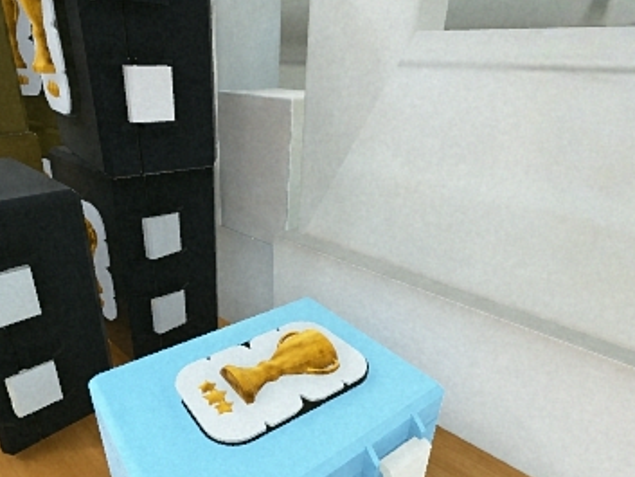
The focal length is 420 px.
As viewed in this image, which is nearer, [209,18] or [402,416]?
[402,416]

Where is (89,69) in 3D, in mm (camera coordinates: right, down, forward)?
(-94, -68, 167)

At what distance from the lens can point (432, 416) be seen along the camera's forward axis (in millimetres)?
171

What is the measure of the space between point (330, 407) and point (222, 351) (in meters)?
0.051

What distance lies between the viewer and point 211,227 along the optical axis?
0.812ft

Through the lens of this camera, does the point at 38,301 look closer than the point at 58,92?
Yes

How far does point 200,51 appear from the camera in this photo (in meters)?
0.194

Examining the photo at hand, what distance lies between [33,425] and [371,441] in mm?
157

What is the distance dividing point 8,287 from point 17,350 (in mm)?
34

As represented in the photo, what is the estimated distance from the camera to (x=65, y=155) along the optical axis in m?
0.232

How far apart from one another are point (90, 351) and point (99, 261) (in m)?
0.060

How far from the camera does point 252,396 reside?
14.7 cm

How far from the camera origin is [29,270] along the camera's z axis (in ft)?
0.509

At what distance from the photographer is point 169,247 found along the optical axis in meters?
0.224

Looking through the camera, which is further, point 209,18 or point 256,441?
point 209,18

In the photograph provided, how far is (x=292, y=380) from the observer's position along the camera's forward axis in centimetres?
16.0

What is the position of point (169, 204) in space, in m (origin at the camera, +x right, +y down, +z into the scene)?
(-0.083, -0.017, 0.225)
